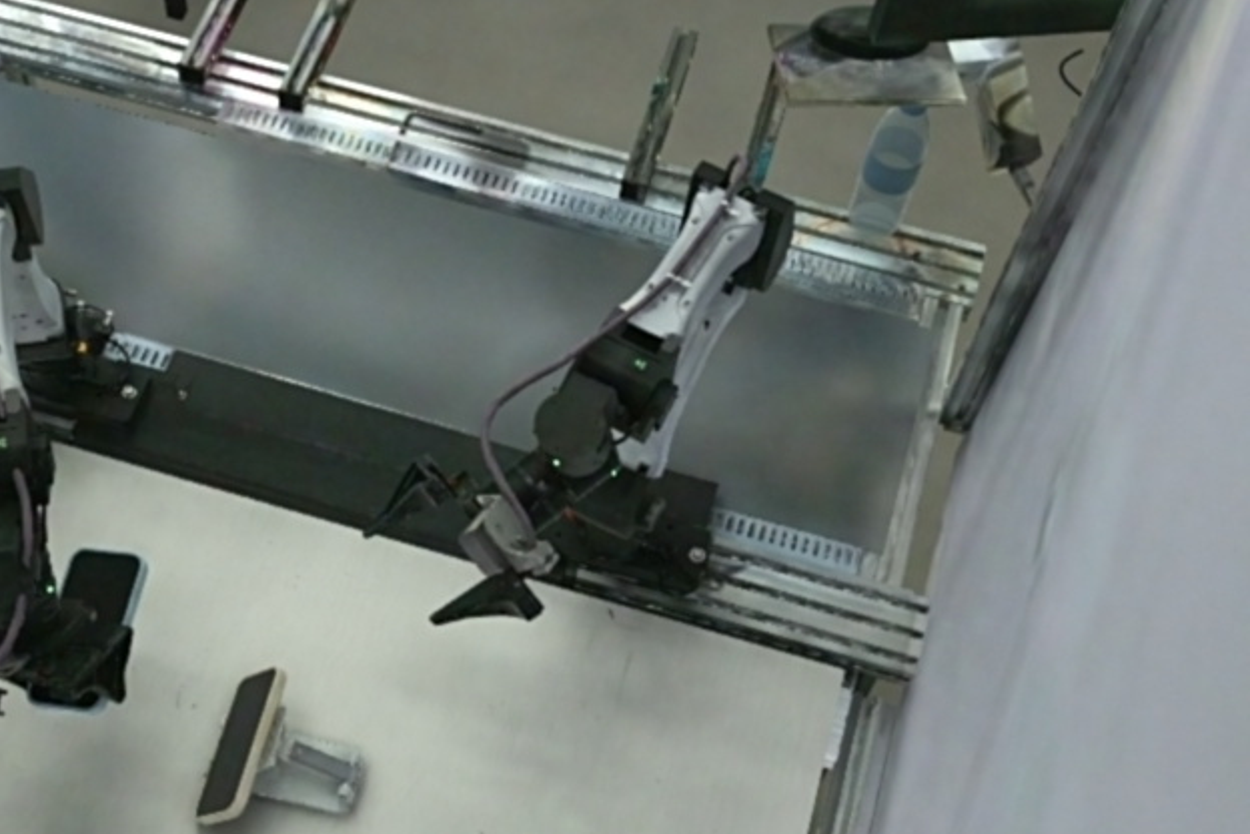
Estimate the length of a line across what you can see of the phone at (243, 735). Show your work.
Physical size ≈ 15.5 cm
Opposite edges: (215, 821), (267, 667)
Size in pixels = sqrt((267 - 215)^2 + (821 - 667)^2) = 163 px
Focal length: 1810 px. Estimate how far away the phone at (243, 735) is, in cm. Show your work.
Depth = focal length * physical size / size in pixels = 1810 * 15.5 / 163 = 172.1 cm
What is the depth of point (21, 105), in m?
2.094
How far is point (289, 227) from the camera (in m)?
2.023
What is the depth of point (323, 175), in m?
2.059
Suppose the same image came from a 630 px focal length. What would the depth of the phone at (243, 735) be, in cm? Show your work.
Depth = focal length * physical size / size in pixels = 630 * 15.5 / 163 = 59.9 cm
